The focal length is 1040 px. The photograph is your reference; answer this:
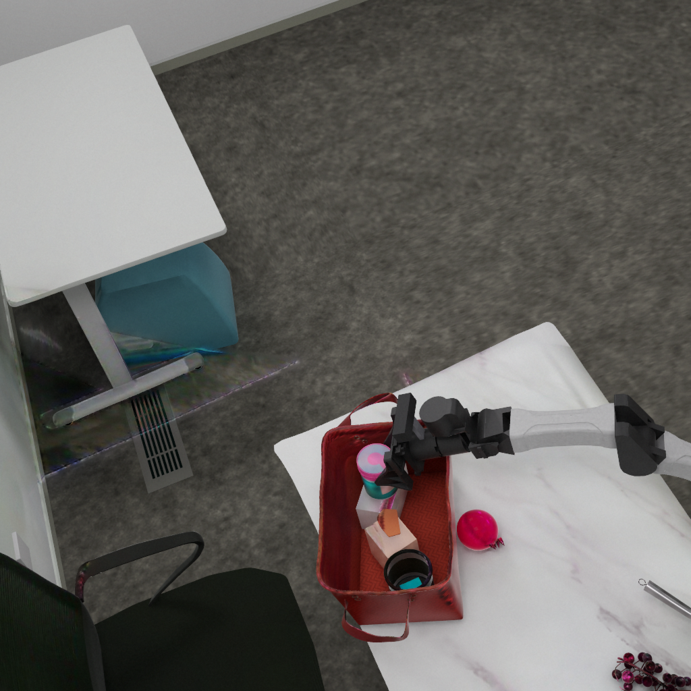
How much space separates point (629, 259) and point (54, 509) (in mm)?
2008

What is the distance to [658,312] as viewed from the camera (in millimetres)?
3271

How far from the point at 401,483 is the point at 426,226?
1.909 metres

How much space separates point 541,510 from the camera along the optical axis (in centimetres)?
205.0

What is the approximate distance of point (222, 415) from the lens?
329.9 cm

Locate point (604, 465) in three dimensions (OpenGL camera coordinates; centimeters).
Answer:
(52.2, -24.3, -209.2)

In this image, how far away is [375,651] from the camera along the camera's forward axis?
1914 millimetres

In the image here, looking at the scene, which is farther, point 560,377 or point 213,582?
point 213,582

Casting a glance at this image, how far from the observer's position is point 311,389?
3308 mm

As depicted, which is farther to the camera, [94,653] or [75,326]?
[75,326]

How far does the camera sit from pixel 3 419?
9.999 feet

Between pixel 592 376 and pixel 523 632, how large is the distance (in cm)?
139.7

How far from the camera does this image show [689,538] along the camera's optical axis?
77.18 inches

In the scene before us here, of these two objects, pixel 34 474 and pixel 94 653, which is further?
pixel 34 474

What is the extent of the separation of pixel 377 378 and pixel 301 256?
0.665m

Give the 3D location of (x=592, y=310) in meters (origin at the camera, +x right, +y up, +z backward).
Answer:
(0.790, 0.113, -3.326)

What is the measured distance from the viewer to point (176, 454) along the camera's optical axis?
3226mm
